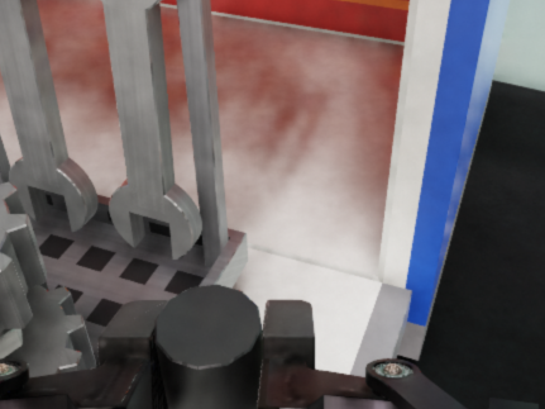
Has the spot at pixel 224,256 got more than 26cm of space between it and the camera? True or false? false
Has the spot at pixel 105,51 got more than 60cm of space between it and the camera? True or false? false
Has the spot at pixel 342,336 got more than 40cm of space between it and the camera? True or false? false
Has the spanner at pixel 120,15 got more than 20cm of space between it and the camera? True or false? false
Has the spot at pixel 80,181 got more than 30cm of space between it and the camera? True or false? false
